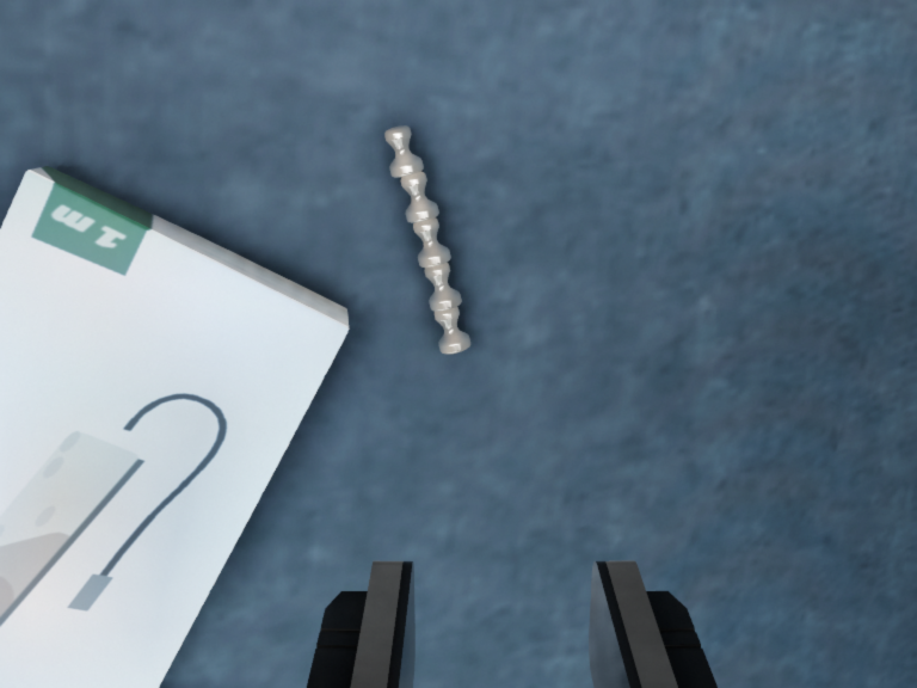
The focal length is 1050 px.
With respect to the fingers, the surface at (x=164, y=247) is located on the left.
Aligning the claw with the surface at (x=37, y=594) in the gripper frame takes 149 millimetres to the left and 96 millimetres down.
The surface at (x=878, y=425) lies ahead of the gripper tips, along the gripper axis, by 222 millimetres.
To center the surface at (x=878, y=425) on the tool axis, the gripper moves 154 millimetres to the right and 64 millimetres down.
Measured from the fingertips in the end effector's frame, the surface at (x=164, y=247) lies 100 millimetres to the left, 20 millimetres up and 171 millimetres forward.
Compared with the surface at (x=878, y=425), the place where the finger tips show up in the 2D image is lower.
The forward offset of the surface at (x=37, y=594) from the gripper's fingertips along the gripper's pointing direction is 155 millimetres.
